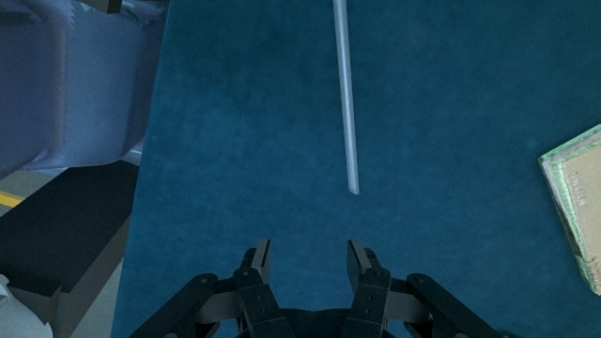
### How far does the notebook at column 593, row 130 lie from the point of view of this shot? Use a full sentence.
The z-distance from the camera to the notebook at column 593, row 130 is 33.5 cm.

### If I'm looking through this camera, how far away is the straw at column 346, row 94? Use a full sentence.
From where the picture was taken, the straw at column 346, row 94 is about 30.8 cm away.

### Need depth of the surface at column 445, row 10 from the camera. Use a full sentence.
The picture puts the surface at column 445, row 10 at a depth of 28.9 cm.

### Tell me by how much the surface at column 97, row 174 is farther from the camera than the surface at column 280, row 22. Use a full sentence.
How much farther the surface at column 97, row 174 is than the surface at column 280, row 22 from the camera: 34.2 cm.

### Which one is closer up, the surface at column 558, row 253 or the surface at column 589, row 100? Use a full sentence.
From the camera's viewpoint, the closer of the surface at column 558, row 253 and the surface at column 589, row 100 is the surface at column 589, row 100.

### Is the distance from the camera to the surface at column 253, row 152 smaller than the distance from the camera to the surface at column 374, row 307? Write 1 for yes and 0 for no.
0

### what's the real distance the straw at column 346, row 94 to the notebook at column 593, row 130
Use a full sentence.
The straw at column 346, row 94 and the notebook at column 593, row 130 are 25.2 cm apart.

